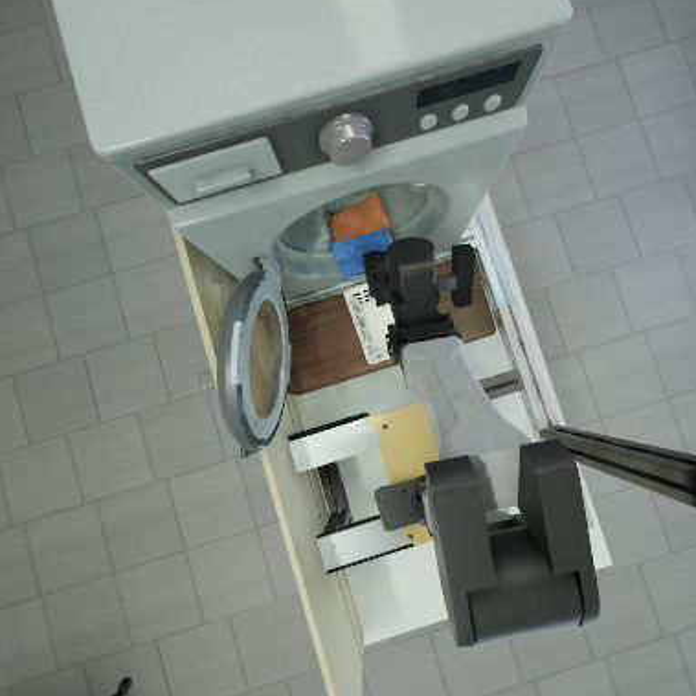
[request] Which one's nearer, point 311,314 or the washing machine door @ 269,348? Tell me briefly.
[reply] the washing machine door @ 269,348
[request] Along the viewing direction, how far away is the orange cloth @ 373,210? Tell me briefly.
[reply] Its depth is about 632 millimetres.
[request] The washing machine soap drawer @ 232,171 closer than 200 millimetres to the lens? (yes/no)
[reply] No
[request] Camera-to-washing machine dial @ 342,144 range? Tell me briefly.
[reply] Looks like 325 millimetres.
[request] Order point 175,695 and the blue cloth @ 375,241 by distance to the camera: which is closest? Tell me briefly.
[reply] It's the blue cloth @ 375,241.
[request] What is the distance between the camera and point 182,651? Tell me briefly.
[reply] Maybe 1555 millimetres.
